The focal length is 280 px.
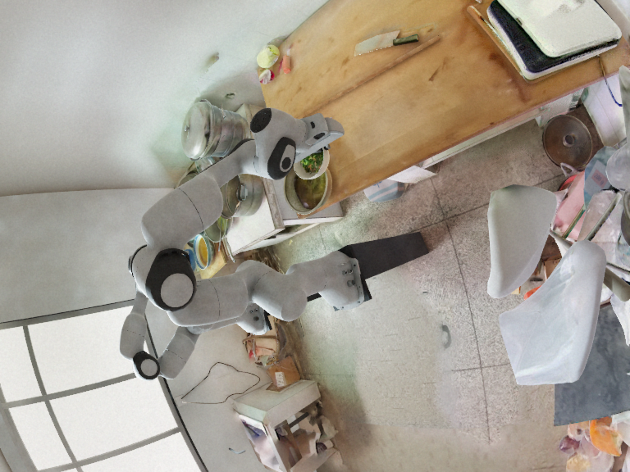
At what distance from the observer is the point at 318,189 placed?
1.054m

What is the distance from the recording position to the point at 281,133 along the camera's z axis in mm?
644

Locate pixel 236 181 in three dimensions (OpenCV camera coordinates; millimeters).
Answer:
(-474, -330, 1624)

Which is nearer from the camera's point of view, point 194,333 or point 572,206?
point 572,206

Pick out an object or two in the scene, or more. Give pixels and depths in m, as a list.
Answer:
- rounded rectangular box (564, 43): 0.383 m
- cleaver (389, 42): 0.810 m
- steamer lid (190, 142): 1.353 m

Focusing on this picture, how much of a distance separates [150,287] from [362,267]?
0.749 meters

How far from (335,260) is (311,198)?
0.921 ft

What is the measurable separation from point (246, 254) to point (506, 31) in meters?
2.588

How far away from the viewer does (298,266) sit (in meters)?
0.838

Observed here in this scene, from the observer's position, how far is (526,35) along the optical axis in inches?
18.13

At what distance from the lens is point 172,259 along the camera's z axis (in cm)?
46.3

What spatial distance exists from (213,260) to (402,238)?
1236mm

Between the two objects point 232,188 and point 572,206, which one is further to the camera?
point 232,188

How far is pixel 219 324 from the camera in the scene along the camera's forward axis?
119.2 centimetres

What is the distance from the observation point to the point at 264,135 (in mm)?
624

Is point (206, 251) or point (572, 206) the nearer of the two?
point (572, 206)

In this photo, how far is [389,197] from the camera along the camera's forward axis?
1.615m

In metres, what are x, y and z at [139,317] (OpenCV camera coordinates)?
(-0.729, 0.338, 0.965)
